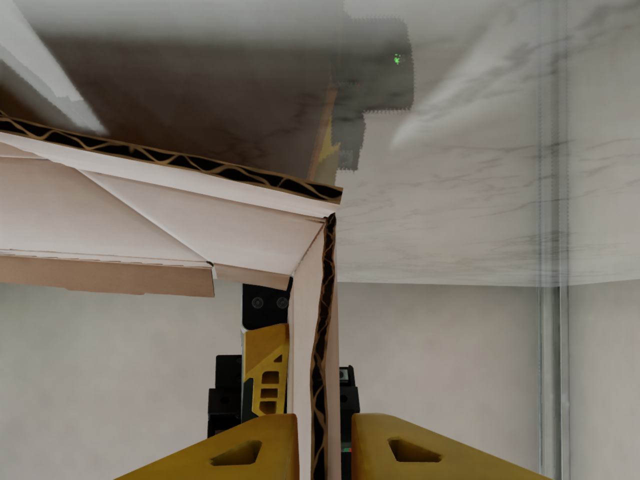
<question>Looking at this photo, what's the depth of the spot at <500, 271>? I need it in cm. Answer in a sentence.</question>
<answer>From where the picture was taken, the spot at <500, 271> is about 53.4 centimetres away.</answer>
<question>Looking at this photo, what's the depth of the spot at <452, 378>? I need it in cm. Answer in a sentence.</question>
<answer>From where the picture was taken, the spot at <452, 378> is about 87.9 centimetres away.</answer>
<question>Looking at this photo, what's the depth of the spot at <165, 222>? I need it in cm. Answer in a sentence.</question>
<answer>From where the picture was taken, the spot at <165, 222> is about 20.2 centimetres away.</answer>
